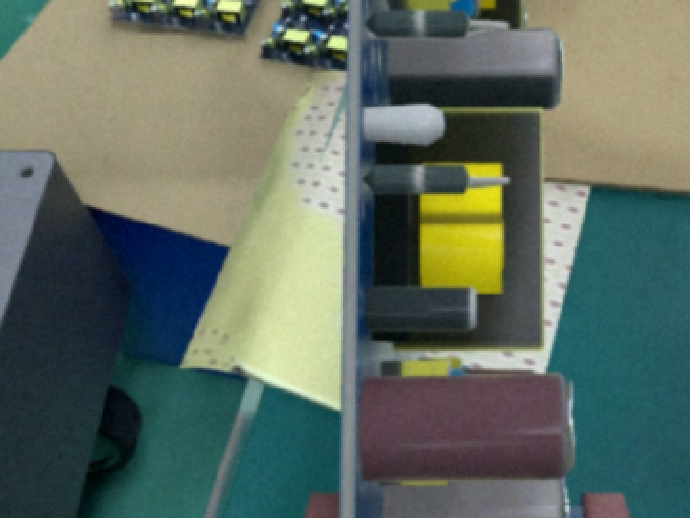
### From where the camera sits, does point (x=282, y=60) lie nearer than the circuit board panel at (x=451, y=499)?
No.

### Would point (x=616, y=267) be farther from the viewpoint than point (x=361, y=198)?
Yes.

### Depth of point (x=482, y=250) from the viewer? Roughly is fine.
Approximately 4 inches.

